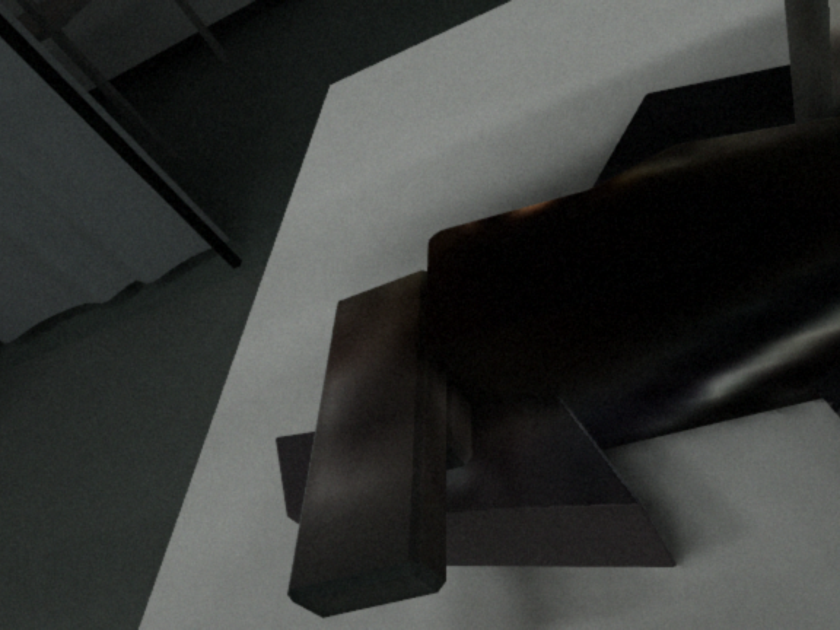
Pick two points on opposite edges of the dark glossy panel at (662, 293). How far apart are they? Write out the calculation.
Physical size ~ 12.2 cm
Edge pixels: (633, 166), (694, 428)
Apparent size = sqrt((694 - 633)**2 + (428 - 166)**2) = 269 px
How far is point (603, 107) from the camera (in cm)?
50.6
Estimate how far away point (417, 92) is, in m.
0.674
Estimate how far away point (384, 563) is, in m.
0.197
